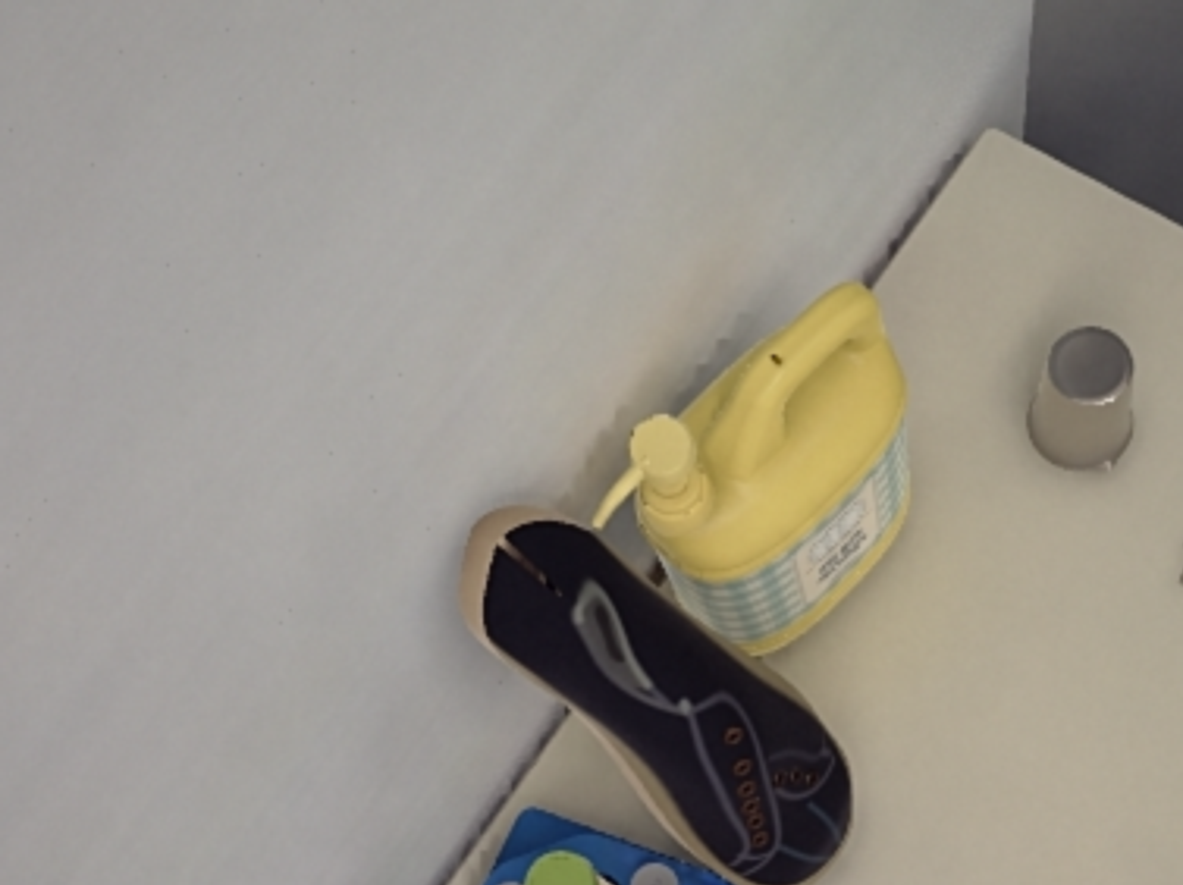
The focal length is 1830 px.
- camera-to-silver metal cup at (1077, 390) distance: 96cm
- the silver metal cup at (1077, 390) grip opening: 6cm
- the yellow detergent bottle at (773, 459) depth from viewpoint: 85cm
